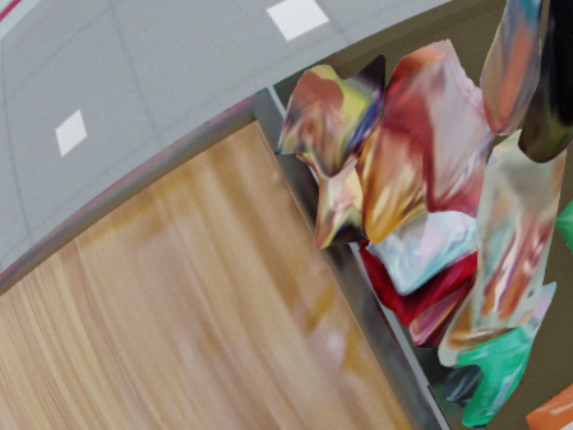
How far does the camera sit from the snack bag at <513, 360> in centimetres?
Estimated at 36.2 centimeters.
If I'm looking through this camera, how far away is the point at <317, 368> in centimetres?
It's roughly 44.6 centimeters from the lens.
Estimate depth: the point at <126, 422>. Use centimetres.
About 48.9 centimeters.
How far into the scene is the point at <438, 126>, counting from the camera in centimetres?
Roughly 39.4 centimeters from the viewpoint.
